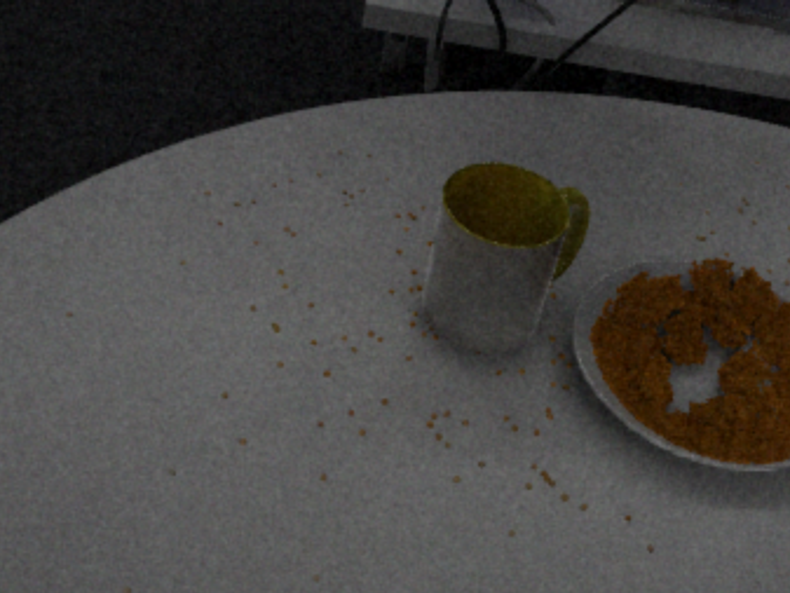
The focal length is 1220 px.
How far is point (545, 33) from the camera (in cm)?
104.4
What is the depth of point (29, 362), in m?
0.737
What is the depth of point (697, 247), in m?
0.923
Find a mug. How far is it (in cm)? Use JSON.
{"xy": [486, 312], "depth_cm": 77.3}
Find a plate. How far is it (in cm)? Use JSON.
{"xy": [608, 287], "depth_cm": 84.8}
